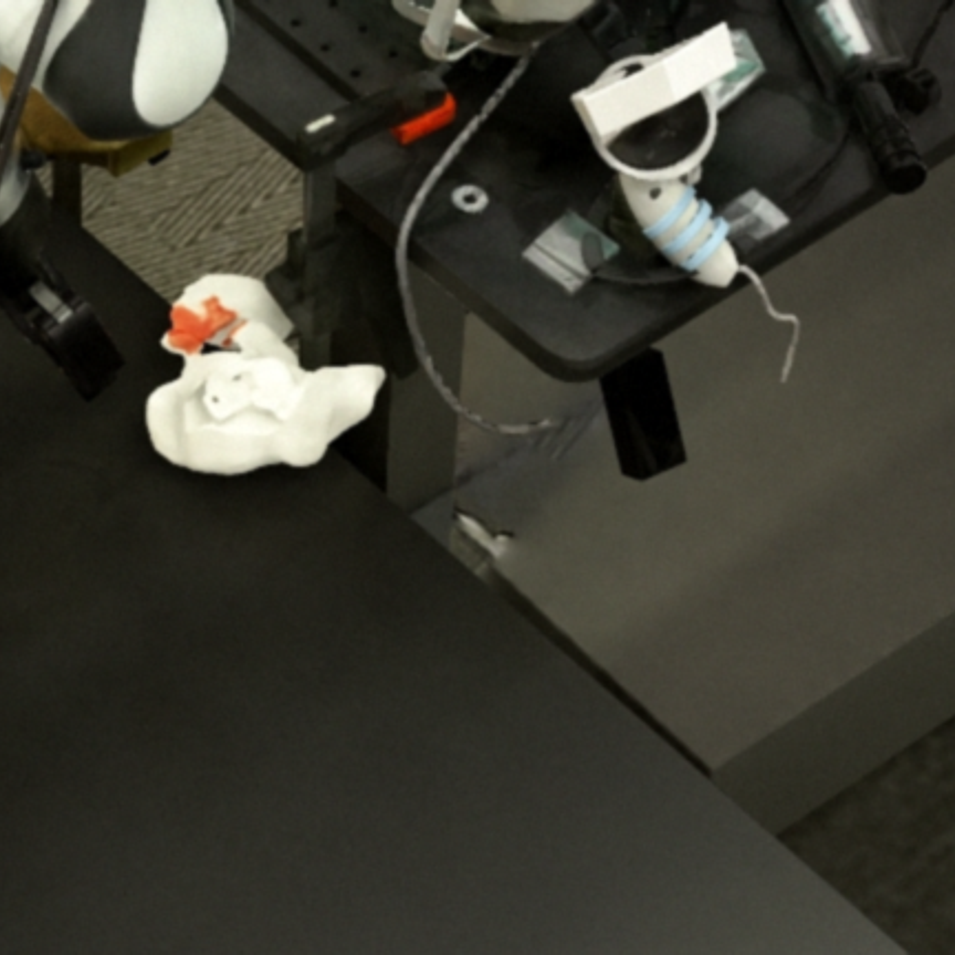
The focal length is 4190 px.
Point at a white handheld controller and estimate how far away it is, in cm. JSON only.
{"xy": [653, 149], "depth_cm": 216.7}
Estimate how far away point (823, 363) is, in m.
3.024
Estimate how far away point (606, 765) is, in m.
2.187
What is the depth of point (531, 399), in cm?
299.5
